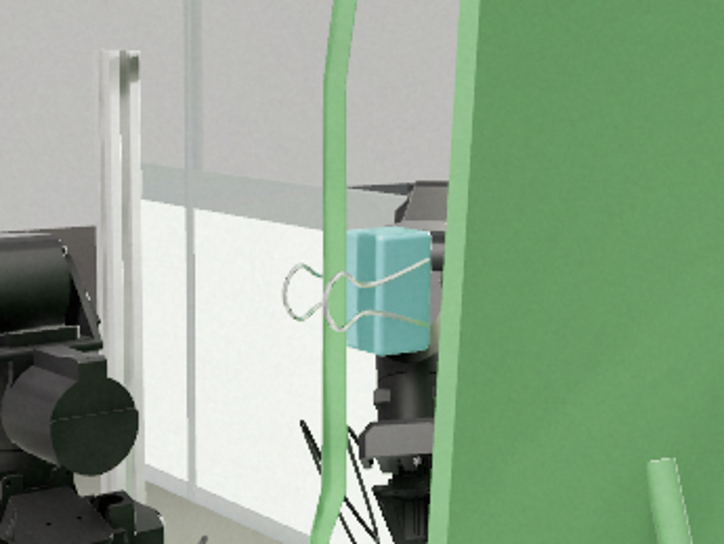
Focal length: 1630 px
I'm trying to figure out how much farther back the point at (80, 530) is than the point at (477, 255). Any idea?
404 millimetres.
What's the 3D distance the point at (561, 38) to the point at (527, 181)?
49 millimetres.
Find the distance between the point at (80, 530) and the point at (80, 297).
140 millimetres.
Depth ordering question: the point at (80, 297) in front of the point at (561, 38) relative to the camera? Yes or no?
No.
